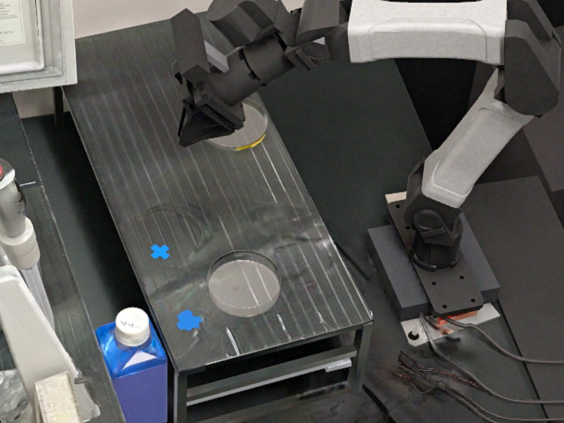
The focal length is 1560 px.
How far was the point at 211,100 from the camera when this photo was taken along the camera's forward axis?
1866mm

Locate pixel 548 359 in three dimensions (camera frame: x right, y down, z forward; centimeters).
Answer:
(35.0, 19.5, 205.4)

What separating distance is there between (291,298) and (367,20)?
353 mm

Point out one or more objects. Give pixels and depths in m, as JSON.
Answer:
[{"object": "clear petri dish", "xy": [229, 275], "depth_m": 1.918}, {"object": "white pipette", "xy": [11, 226], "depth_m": 1.548}, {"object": "white bottle cap", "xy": [130, 326], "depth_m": 1.821}]

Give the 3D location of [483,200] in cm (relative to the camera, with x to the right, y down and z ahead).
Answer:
(28.9, -1.6, 224.4)

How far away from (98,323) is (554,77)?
2.236 ft

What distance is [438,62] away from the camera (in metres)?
2.508

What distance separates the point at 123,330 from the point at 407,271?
45.2 centimetres

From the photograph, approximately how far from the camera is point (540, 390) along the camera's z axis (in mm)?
2030

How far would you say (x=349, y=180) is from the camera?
2247 millimetres

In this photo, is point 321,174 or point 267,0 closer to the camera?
point 267,0

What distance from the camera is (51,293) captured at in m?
1.889

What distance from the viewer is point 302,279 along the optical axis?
192.2cm

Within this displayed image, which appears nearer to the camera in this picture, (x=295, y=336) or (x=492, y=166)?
(x=295, y=336)

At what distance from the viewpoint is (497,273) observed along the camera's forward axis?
7.073 ft

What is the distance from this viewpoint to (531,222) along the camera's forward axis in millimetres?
2222

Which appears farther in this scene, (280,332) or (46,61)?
(46,61)

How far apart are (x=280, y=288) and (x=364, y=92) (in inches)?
21.49
